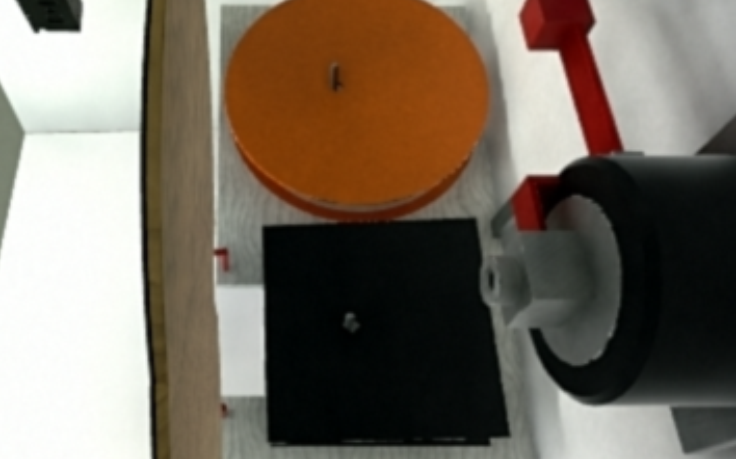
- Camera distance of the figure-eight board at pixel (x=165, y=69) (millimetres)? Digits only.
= 92
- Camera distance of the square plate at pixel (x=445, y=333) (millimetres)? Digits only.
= 396
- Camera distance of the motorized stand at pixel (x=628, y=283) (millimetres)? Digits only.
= 210
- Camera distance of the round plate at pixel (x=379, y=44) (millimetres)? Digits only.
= 487
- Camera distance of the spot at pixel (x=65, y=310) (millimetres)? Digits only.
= 620
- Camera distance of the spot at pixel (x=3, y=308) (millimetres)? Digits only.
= 610
